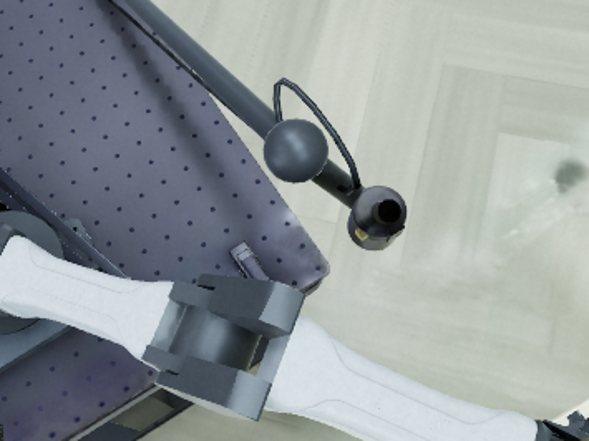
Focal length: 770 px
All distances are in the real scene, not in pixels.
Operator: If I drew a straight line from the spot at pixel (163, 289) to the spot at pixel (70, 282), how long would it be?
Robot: Around 3.7 inches.
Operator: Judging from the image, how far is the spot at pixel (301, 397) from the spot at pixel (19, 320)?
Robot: 16.0 inches
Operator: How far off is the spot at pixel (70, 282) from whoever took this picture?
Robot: Approximately 25.0 inches.
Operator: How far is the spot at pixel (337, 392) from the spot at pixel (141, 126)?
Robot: Roughly 19.1 inches.
